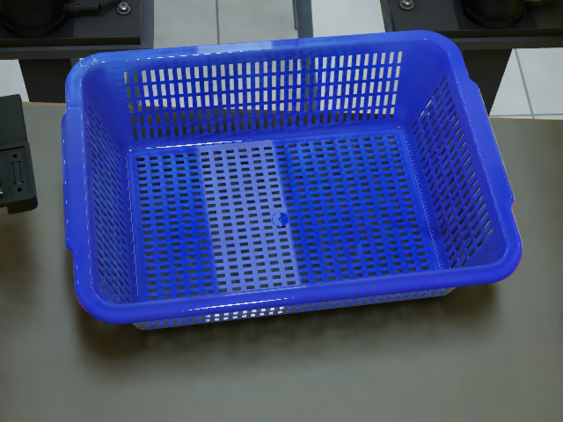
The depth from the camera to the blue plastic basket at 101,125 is 33.8 inches.
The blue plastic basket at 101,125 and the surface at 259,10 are 48.5 inches apart.
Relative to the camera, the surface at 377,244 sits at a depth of 34.3 inches.
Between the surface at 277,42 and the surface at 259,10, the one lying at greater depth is the surface at 259,10.
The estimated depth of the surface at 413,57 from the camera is 35.1 inches.
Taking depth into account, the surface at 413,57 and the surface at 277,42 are 4.9 inches apart.
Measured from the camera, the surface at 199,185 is 35.3 inches away.
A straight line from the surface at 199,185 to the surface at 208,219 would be 1.6 inches long.
